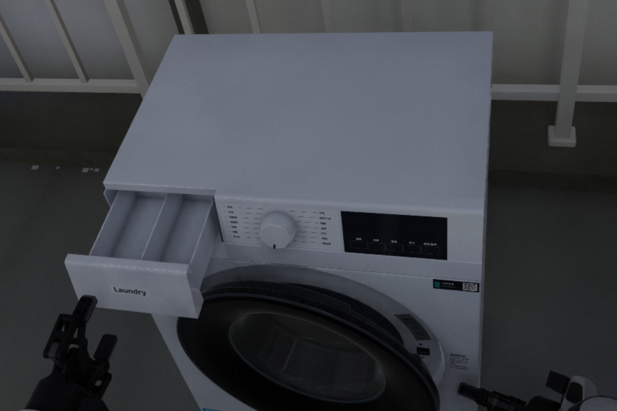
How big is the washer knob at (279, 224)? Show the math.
Physical span ≈ 5.7 cm
Endpoints: (269, 245), (285, 212)
Span in the image = √((285 - 269)² + (245 - 212)²) = 37 px
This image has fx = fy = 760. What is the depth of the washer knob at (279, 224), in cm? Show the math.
Distance from the camera = focal length · physical span / span in the image = 760 · 5.7 / 37 = 117.1 cm
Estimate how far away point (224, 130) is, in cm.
126.8
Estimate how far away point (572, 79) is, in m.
1.961
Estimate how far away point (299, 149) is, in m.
1.203
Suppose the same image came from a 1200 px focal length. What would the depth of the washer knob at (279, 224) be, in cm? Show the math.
Distance from the camera = focal length · physical span / span in the image = 1200 · 5.7 / 37 = 184.9 cm
